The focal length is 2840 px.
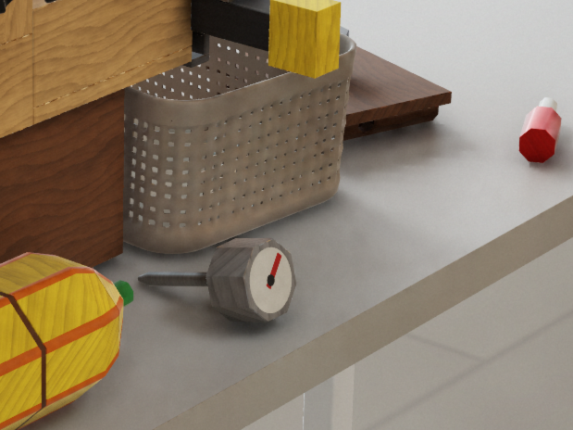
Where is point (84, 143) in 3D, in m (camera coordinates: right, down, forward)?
(-0.069, -0.024, 0.968)

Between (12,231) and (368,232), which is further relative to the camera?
(368,232)

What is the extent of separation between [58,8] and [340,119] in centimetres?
15.0

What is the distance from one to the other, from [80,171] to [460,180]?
0.177m

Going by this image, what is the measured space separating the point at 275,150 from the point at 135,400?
152 millimetres

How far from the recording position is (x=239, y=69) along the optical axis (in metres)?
1.090

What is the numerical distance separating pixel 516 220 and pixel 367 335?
10.1 cm

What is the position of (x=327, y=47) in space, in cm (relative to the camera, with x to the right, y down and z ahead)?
(1.4, -5.7, 96.4)

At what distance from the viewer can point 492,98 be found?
3.830 feet

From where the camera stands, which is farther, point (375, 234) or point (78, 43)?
point (375, 234)

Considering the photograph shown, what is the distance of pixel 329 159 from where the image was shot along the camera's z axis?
104.6 cm

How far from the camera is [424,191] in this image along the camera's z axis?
1071 millimetres

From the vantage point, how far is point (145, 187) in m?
0.998

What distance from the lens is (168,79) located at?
1.121m

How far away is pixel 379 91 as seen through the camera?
1120 mm

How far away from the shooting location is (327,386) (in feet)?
5.579
